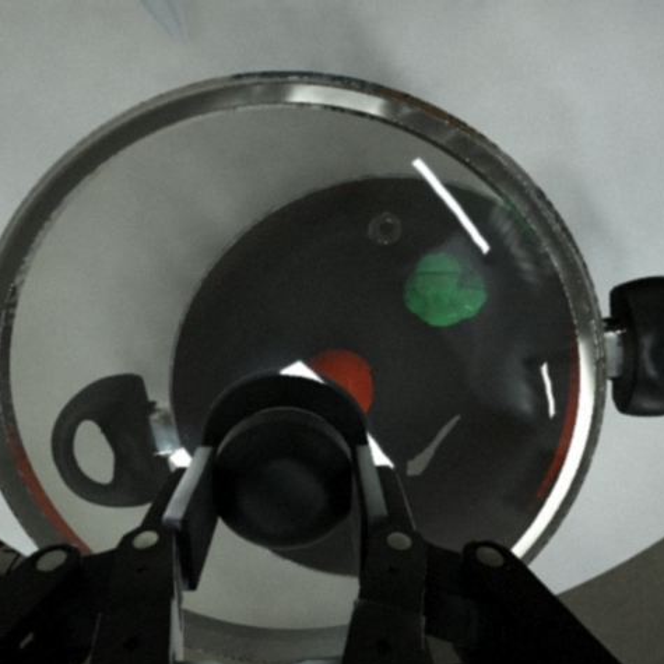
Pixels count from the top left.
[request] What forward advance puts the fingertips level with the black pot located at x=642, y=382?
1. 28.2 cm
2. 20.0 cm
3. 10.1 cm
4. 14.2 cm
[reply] 3.
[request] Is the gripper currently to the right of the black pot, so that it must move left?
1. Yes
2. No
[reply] 2.
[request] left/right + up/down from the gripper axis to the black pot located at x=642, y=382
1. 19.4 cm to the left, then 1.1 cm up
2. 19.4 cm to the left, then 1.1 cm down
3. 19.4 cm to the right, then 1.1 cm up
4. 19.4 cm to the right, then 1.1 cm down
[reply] 4.
